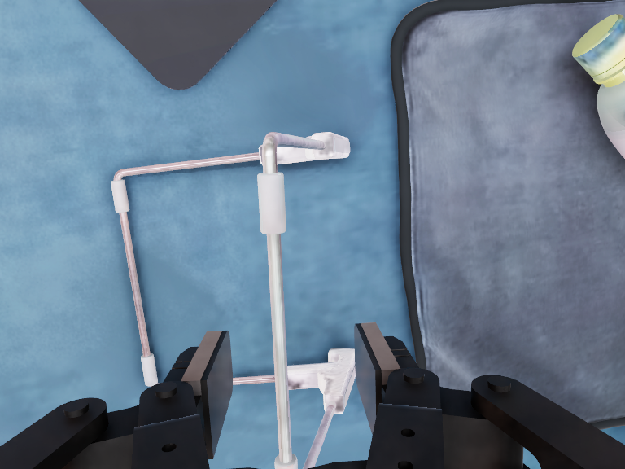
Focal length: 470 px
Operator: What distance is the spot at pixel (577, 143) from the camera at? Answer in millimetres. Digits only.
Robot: 311
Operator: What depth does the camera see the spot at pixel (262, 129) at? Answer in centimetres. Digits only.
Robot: 30.1
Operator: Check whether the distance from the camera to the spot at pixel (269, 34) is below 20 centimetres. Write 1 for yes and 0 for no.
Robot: 0
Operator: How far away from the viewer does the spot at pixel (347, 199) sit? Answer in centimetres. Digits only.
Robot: 31.3
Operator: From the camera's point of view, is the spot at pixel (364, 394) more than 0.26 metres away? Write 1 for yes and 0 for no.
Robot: 0
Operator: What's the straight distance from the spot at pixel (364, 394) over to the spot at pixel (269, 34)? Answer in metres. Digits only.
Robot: 0.233
